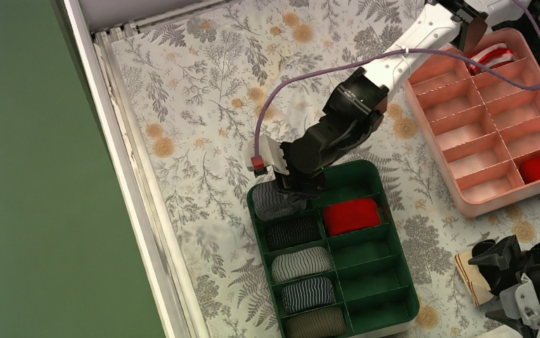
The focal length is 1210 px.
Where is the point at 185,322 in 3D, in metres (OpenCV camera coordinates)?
(-0.148, 0.270, 2.128)

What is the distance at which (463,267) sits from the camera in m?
2.11

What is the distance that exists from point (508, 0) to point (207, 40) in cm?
59.0

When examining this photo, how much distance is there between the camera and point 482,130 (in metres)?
2.24

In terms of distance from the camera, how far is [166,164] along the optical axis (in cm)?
224.2

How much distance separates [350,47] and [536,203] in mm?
465

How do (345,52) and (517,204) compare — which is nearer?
(517,204)

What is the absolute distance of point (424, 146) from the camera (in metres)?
2.24

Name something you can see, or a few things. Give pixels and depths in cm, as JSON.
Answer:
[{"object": "grey rolled socks", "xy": [264, 202], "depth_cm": 206.8}]

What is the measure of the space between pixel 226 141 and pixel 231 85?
0.12 meters

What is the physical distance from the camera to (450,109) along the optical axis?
2263 millimetres

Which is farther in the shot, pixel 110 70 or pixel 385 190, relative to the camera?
pixel 110 70

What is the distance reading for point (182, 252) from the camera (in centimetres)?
216.8

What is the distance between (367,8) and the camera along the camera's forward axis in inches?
93.13

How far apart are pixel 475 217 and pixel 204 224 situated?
49.1 cm

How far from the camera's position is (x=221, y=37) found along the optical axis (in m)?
2.35

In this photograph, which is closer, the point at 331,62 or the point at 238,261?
the point at 238,261

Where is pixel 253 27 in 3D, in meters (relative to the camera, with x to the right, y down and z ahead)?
(-0.032, -0.277, 2.358)
